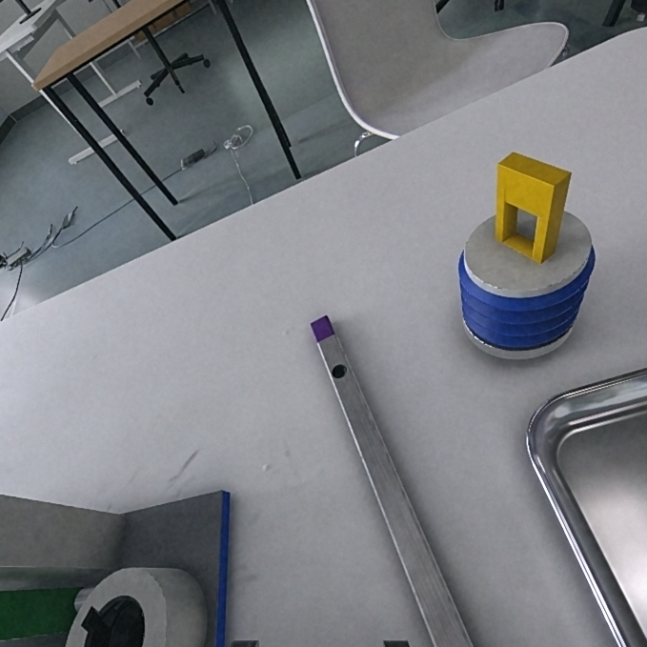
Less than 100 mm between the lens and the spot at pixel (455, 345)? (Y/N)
N

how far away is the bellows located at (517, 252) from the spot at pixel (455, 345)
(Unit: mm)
72 mm

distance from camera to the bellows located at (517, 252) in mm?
159 mm

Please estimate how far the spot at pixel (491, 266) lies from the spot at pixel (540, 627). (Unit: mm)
152 mm

